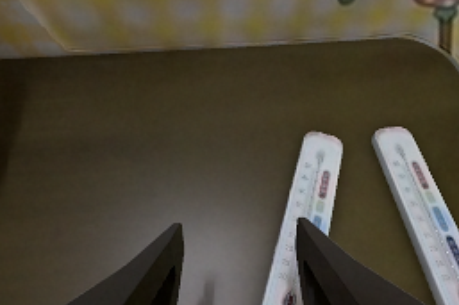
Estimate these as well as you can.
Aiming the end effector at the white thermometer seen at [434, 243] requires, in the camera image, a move down.
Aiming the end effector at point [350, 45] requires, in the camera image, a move up.
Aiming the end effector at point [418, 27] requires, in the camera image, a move up.
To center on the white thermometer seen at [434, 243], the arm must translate right.
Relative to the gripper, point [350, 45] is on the right.
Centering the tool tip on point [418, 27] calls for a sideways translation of 0.177 meters to the right.
